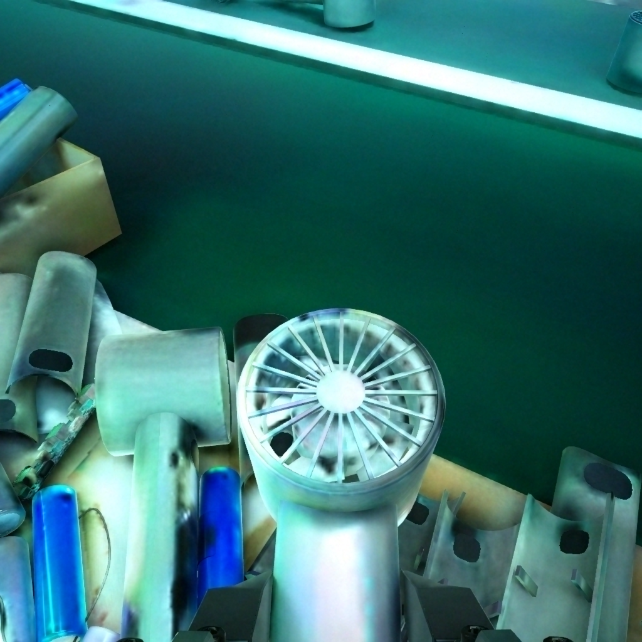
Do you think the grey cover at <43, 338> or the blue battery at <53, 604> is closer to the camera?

The blue battery

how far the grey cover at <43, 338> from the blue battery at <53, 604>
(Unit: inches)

5.1 inches

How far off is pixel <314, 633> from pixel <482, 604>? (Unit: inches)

4.4 inches

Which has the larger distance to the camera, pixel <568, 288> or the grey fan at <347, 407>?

Pixel <568, 288>

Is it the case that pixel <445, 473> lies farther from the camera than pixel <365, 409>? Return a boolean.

True

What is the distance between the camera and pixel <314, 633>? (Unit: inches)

5.7 inches

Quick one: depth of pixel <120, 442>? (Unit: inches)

10.5 inches

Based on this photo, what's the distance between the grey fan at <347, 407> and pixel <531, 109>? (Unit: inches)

18.0 inches

